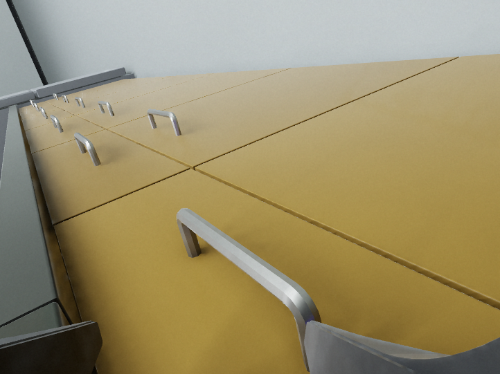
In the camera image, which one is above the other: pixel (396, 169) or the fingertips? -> Pixel (396, 169).
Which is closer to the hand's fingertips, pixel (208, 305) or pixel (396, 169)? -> Pixel (208, 305).
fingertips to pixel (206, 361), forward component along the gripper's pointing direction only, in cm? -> About 1.6 centimetres.
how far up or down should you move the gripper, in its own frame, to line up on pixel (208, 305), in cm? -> Down 4.2 centimetres.
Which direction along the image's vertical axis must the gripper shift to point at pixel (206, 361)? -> Down.
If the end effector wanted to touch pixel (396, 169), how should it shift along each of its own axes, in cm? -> Right 14.5 centimetres, down 1.6 centimetres, forward 17.8 centimetres.
